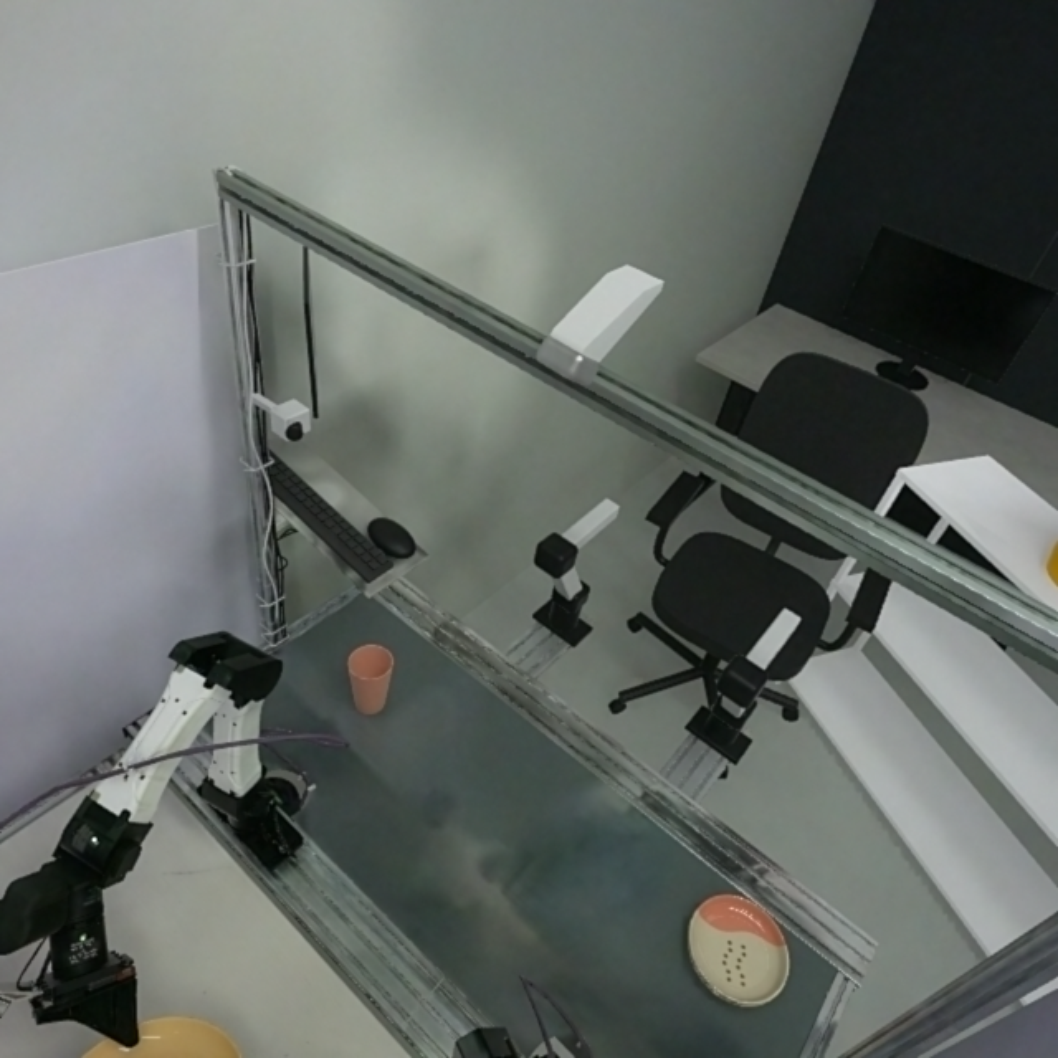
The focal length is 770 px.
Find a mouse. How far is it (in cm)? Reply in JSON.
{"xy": [392, 546], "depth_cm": 133.4}
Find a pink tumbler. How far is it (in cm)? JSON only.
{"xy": [374, 673], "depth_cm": 145.8}
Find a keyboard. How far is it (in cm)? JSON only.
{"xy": [319, 509], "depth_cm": 134.8}
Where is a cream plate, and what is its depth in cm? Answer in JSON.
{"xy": [736, 928], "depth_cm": 124.5}
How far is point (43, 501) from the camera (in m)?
1.017
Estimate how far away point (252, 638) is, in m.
1.540
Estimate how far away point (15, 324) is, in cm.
87.4
